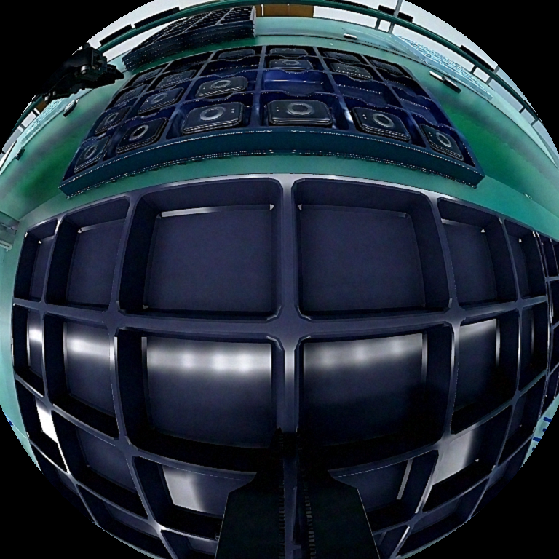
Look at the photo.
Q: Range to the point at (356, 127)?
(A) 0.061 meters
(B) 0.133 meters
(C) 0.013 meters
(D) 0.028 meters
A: (B) 0.133 meters
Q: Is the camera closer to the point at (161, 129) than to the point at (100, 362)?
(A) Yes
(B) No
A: (B) No
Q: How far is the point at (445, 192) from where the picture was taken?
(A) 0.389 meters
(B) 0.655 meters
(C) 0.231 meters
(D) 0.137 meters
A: (D) 0.137 meters
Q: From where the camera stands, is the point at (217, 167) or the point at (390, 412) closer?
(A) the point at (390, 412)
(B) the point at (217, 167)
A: (A) the point at (390, 412)
